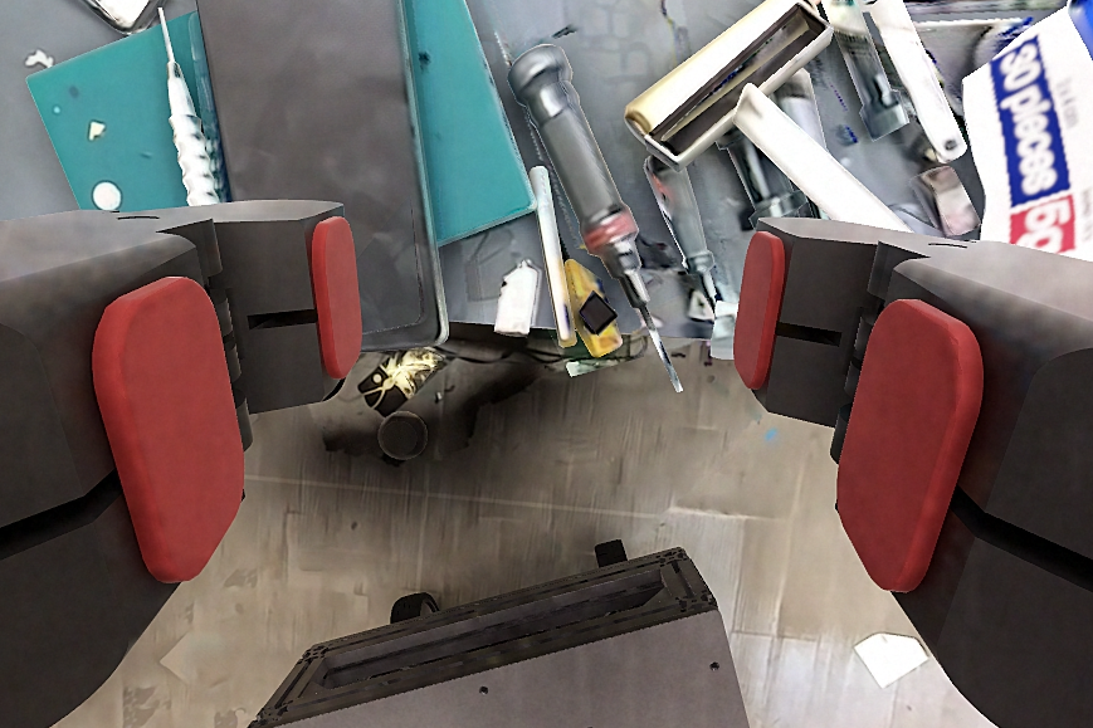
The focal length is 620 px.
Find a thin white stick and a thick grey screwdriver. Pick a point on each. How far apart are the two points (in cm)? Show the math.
Thin white stick: pixel (545, 216), depth ≈ 24.8 cm
Thick grey screwdriver: pixel (540, 92), depth ≈ 23.0 cm
Gap in the image plane ≈ 4.1 cm
Depth gap = 24.8 − 23.0 = 1.8 cm
Total distance = √(gap in the image plane² + depth gap²) = √(4.1² + 1.8²) = 4.5 cm
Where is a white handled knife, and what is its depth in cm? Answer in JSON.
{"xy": [932, 121], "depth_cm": 23.4}
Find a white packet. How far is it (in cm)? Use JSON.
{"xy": [1043, 133], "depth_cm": 23.3}
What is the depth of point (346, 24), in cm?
21.9
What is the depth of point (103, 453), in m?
0.06
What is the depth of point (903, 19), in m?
0.22
